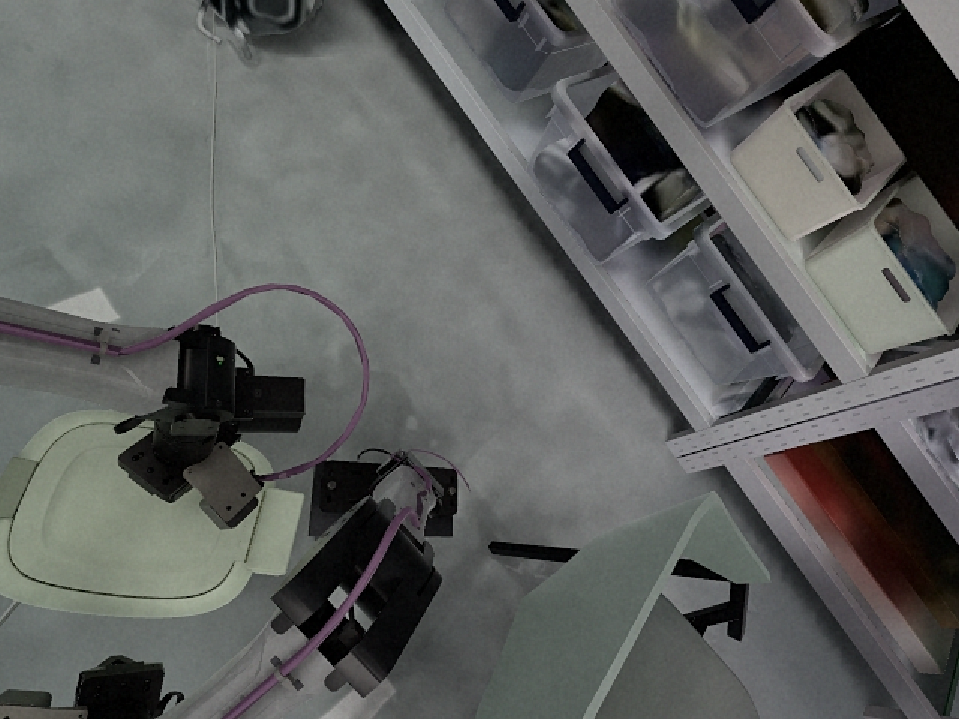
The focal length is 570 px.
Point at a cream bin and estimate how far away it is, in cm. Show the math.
Location: (811, 158)
Edge pixels: (780, 107), (855, 210)
Apparent size = sqrt((855 - 780)^2 + (210 - 107)^2) = 127 px
True size: about 24.6 cm
Distance = focal length * true size / apparent size = 570 * 24.6 / 127 = 110.4 cm
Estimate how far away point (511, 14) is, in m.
1.334
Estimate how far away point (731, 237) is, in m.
1.552
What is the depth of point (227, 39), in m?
1.435
